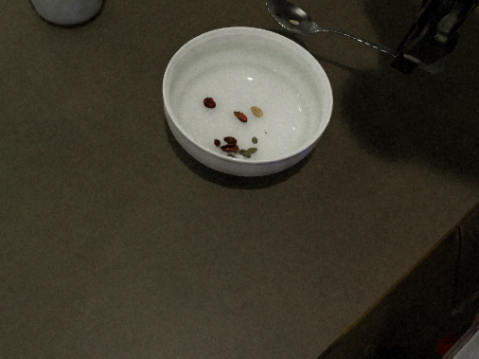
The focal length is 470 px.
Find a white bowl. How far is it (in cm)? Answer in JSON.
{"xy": [251, 62], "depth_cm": 51.8}
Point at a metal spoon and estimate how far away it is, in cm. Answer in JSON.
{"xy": [306, 26], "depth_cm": 52.4}
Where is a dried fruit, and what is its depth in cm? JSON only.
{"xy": [231, 145], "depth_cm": 46.7}
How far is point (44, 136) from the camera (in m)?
0.477
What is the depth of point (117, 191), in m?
0.451
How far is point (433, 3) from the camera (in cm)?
41.6
